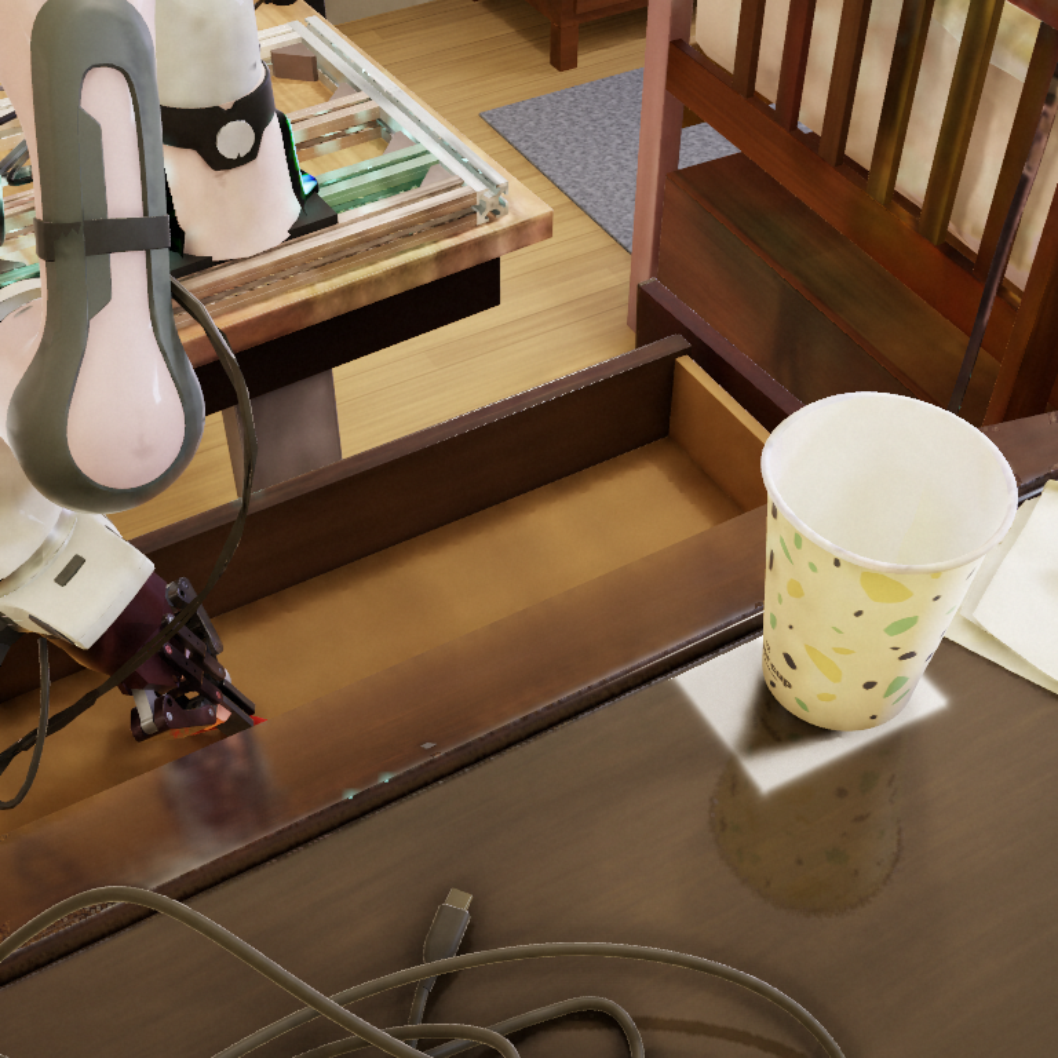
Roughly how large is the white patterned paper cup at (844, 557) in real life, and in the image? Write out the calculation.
Physical size ≈ 12.5 cm
Edges: (769, 688), (933, 406)
Apparent size = sqrt((933 - 769)^2 + (688 - 406)^2) = 326 px
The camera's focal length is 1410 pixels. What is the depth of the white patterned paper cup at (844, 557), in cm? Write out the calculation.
Distance from the camera = focal length * physical size / apparent size = 1410 * 12.5 / 326 = 54.1 cm
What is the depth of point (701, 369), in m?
1.154
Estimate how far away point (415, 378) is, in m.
2.376
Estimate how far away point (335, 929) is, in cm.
48.9
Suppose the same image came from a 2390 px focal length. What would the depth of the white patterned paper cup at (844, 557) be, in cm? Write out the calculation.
Distance from the camera = focal length * physical size / apparent size = 2390 * 12.5 / 326 = 91.6 cm
